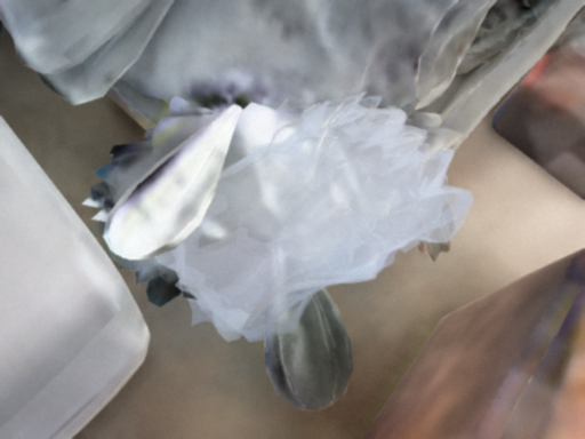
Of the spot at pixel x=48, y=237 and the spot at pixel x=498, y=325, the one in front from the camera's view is the spot at pixel x=48, y=237.
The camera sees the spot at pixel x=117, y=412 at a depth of 24 cm.
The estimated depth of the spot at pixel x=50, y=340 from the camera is 13 cm.
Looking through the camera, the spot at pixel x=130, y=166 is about 19 cm away.
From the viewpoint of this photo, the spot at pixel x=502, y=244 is 33 cm away.
